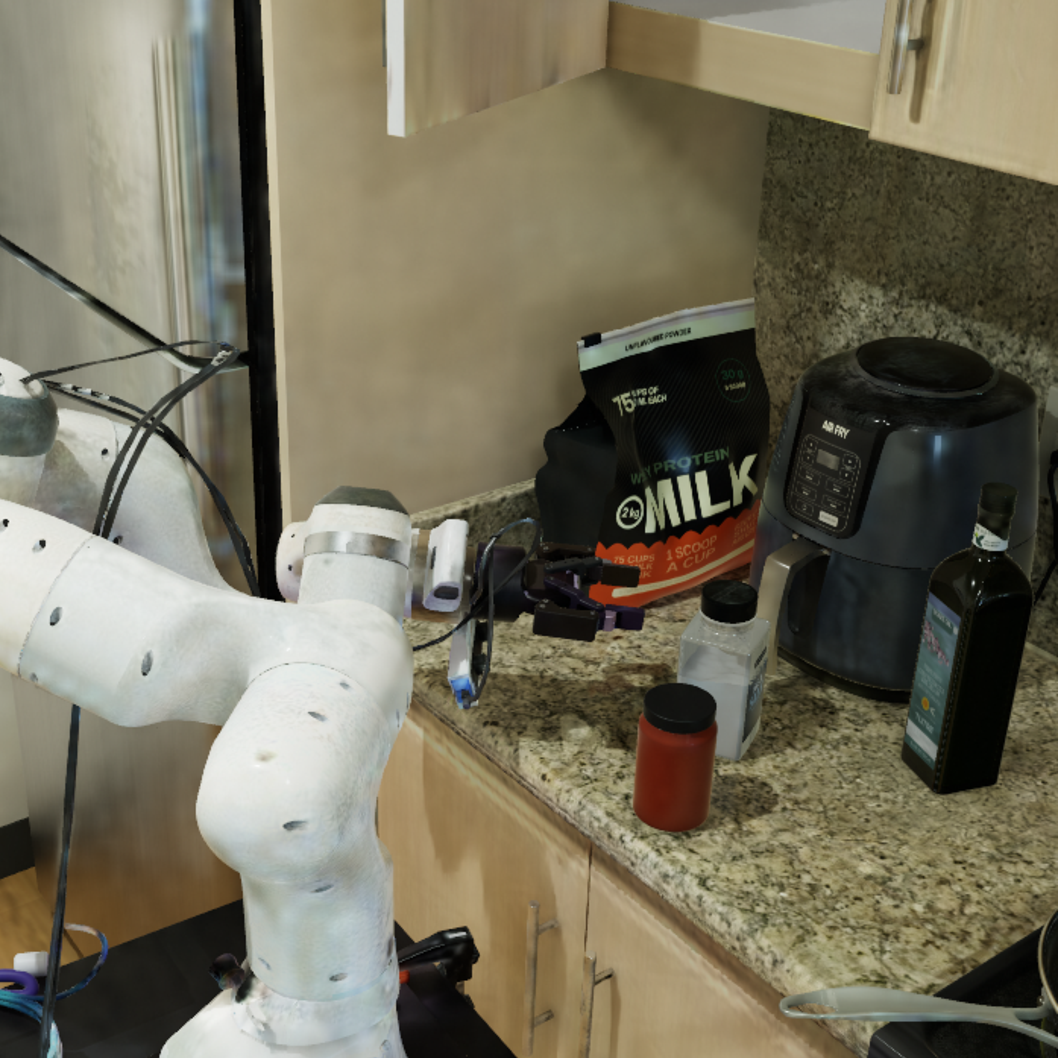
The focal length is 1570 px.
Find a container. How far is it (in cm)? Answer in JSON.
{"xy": [706, 653], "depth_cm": 151.2}
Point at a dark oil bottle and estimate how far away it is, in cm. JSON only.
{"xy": [976, 689], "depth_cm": 145.5}
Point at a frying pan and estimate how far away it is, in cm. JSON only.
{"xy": [876, 999], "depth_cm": 107.3}
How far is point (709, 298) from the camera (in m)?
1.947
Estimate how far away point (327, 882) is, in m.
1.052
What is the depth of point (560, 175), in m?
1.735
